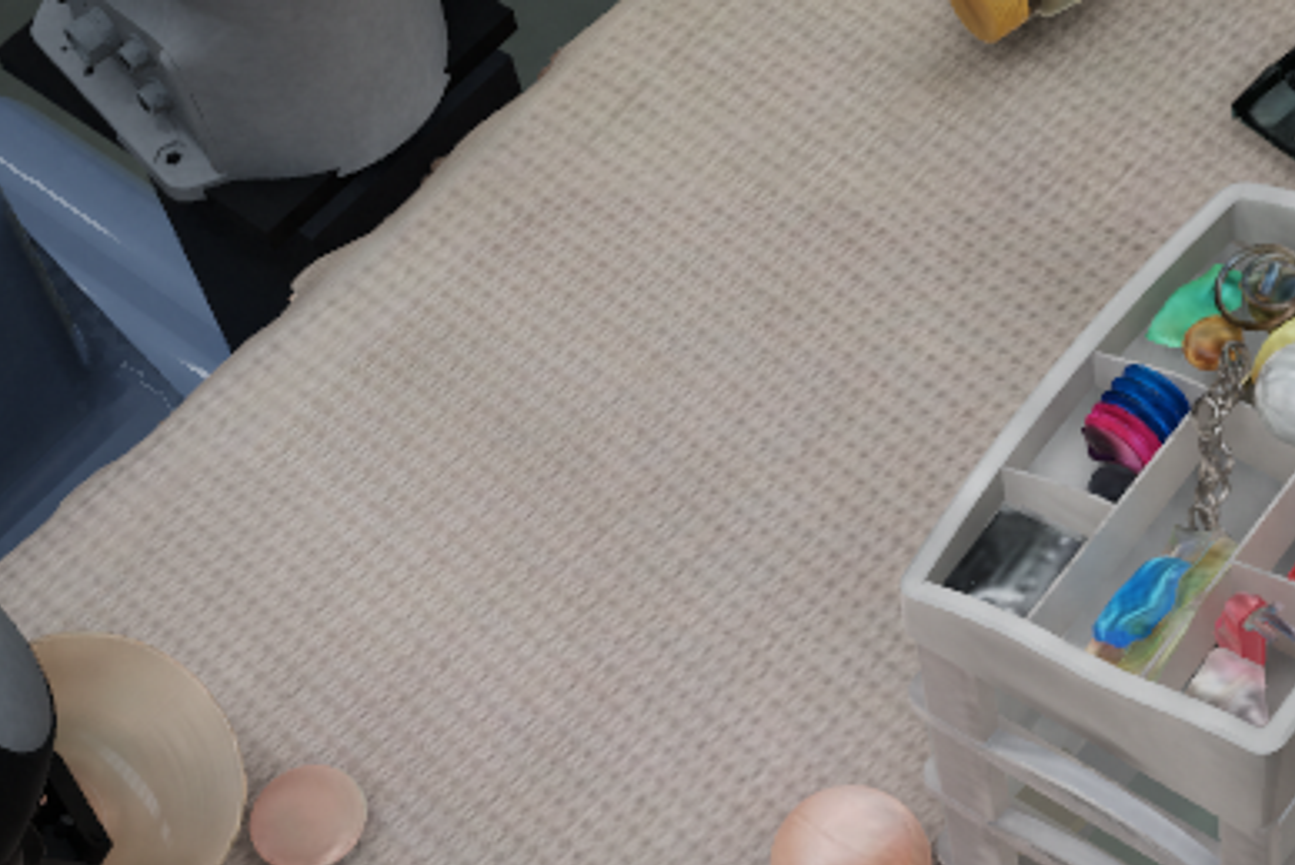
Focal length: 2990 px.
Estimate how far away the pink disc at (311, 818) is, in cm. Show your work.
Actual size ~ 5.0 cm
Edge pixels: (250, 818), (367, 818)
Size in the image = 367 - 250 = 117 px
Distance = focal length * actual size / size in the image = 2990 * 5.0 / 117 = 127.8 cm
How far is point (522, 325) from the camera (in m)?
1.371
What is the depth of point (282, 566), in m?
1.312
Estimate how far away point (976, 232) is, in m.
1.368
